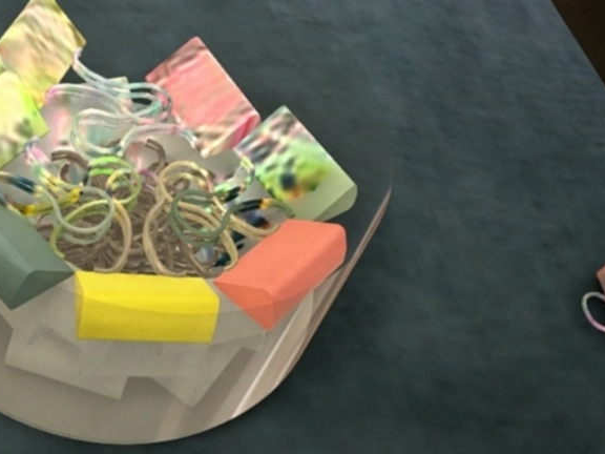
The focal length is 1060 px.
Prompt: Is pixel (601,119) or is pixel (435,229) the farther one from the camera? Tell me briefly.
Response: Of pixel (601,119) and pixel (435,229), the one sitting further away is pixel (601,119).

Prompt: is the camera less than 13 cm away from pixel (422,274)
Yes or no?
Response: No

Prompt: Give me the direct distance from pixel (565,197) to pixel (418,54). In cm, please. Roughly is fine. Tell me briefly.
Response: The straight-line distance between pixel (565,197) and pixel (418,54) is 6 cm.

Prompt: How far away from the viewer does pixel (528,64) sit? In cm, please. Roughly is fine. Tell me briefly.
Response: Relative to the camera, pixel (528,64) sits at a depth of 35 cm.

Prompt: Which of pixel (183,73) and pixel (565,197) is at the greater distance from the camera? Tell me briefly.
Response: Of pixel (183,73) and pixel (565,197), the camera is farther from pixel (565,197).

